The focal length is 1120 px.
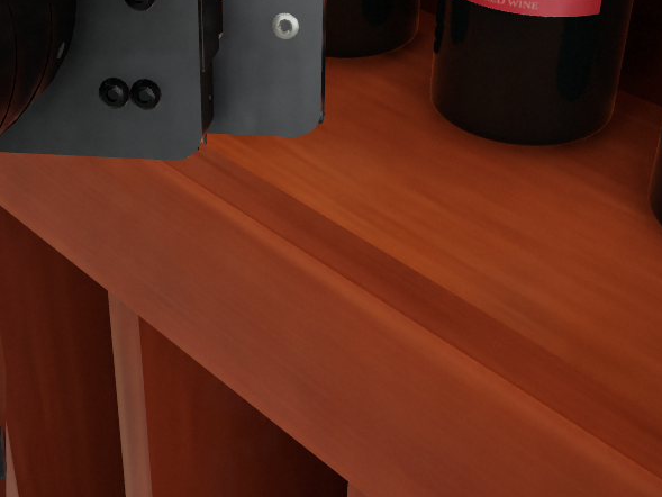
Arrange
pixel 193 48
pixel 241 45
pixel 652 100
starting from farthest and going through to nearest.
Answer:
pixel 652 100 → pixel 241 45 → pixel 193 48

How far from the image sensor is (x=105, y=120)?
0.216 m

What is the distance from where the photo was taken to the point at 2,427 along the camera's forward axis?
0.106 meters

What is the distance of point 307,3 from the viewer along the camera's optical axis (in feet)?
0.734

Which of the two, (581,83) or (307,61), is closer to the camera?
(307,61)

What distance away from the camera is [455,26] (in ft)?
1.402

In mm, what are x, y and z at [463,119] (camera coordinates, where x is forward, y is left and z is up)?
(441, -52, 51)

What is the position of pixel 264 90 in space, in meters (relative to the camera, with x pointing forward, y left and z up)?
(0.232, 0.014, 0.033)

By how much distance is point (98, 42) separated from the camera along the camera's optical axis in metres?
0.210

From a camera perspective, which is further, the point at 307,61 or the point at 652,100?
the point at 652,100

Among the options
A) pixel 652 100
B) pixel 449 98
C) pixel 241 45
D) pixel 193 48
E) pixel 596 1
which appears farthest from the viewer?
pixel 652 100

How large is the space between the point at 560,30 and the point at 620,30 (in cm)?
3.1

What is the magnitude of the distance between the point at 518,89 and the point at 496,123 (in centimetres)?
1.7

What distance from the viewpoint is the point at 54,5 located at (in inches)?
7.64

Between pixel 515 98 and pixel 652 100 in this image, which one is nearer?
pixel 515 98

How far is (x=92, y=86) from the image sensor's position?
0.700 feet

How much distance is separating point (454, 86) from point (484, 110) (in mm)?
16

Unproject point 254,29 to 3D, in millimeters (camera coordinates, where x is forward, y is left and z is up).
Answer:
(227, 15, 44)

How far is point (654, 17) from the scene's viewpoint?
0.461 m

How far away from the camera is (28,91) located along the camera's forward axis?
0.192 meters

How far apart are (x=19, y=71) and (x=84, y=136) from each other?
0.125 ft

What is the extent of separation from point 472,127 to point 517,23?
48 mm
